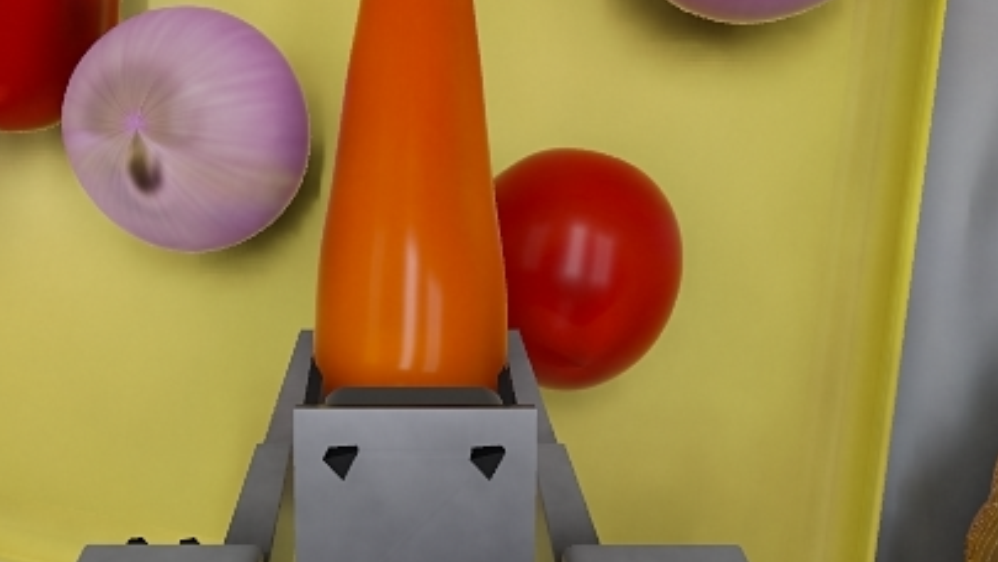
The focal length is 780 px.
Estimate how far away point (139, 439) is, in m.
0.301
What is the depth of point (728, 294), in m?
0.263
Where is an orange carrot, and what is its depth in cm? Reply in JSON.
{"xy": [422, 195], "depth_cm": 17.1}
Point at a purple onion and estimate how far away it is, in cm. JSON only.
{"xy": [161, 112], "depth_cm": 23.3}
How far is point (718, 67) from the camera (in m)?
0.267
